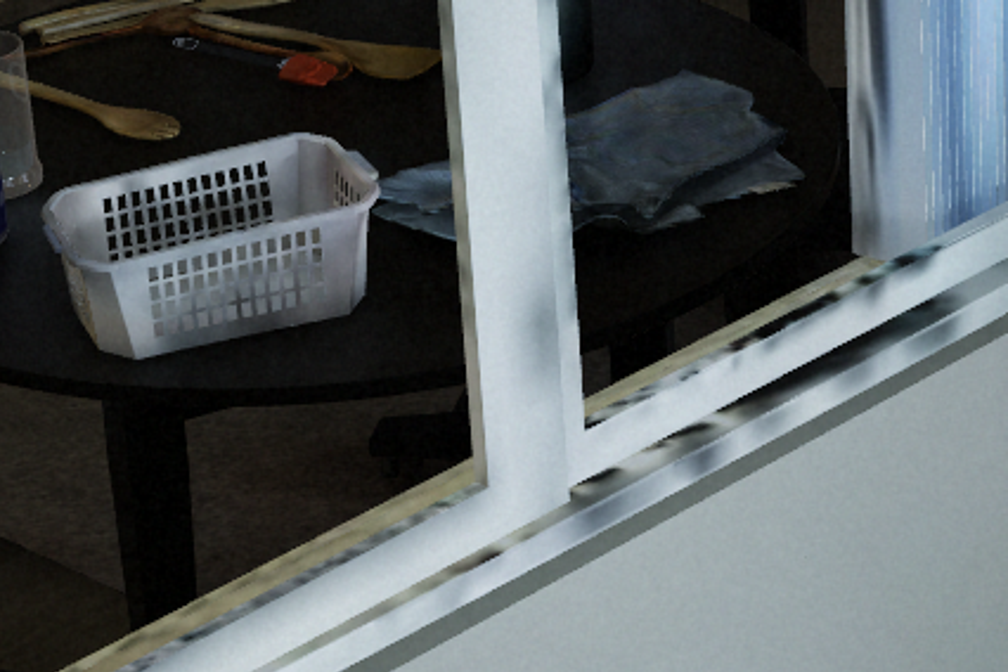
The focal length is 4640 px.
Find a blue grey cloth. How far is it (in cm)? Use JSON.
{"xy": [682, 138], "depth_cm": 461.0}
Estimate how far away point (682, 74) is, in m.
4.737
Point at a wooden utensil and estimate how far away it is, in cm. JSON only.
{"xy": [424, 57], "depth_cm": 486.1}
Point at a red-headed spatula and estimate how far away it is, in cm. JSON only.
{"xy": [311, 72], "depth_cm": 483.6}
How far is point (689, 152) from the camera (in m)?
4.586
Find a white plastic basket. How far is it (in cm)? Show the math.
Pixel: (188, 285)
Endpoints: (66, 277), (368, 213)
Apparent span = √((368 − 66)² + (277 − 213)²) = 309 px
True span ≈ 30.6 cm
Distance from the camera = focal length × true span / apparent span = 4640 × 30.6 / 309 = 459.5 cm
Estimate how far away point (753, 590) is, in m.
3.828
